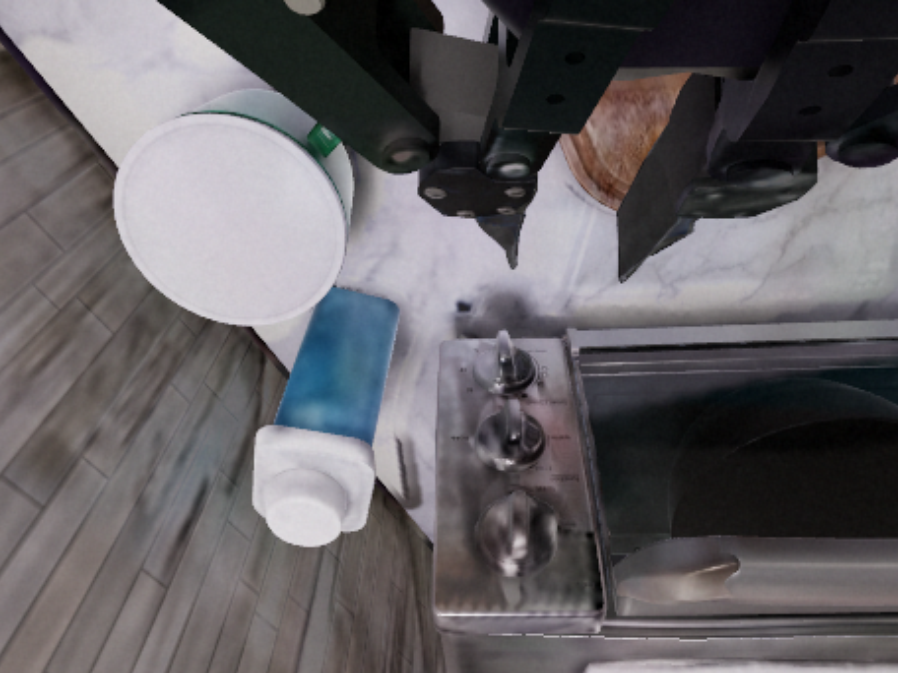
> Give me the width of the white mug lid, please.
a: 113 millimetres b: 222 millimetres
a
